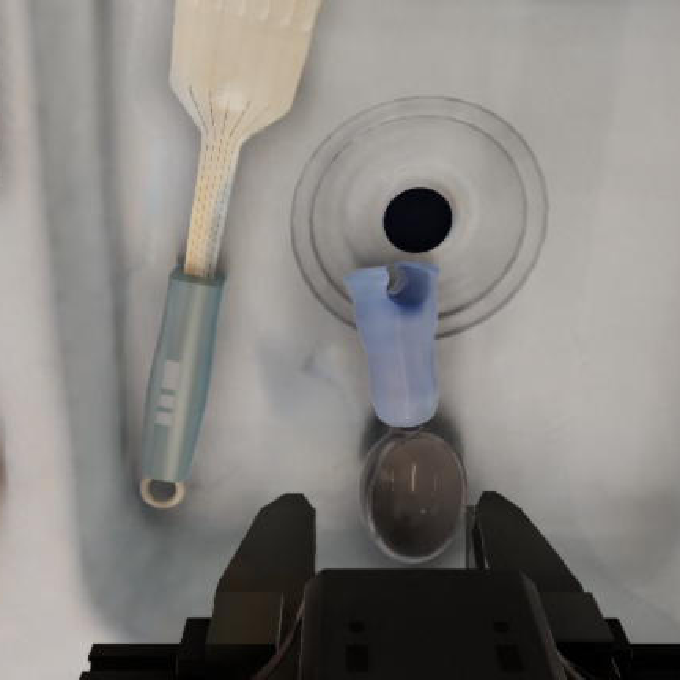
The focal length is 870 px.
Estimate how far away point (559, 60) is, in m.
0.223
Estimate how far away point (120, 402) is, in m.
0.243
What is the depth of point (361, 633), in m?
0.096
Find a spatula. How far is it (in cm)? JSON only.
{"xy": [266, 44], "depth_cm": 21.7}
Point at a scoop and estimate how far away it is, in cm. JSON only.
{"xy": [403, 484], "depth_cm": 25.8}
